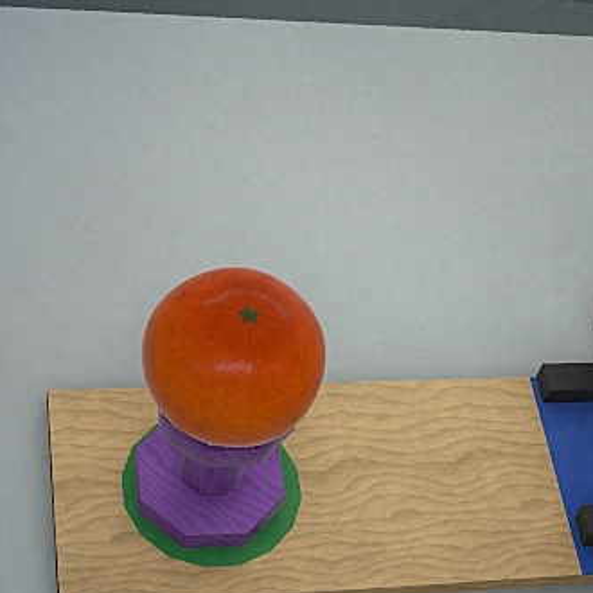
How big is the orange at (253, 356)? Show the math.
Actual size ≈ 7.1 cm
Opposite edges: (141, 356), (324, 356)
Apparent size = 324 - 141 = 183 px
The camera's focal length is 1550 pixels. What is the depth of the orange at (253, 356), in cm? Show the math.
Depth = focal length × actual size / apparent size = 1550 × 7.1 / 183 = 60.1 cm
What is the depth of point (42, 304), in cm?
75.0
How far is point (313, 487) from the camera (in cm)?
70.9
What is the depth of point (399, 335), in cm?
78.6
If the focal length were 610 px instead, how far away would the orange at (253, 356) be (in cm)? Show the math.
Depth = focal length × actual size / apparent size = 610 × 7.1 / 183 = 23.7 cm
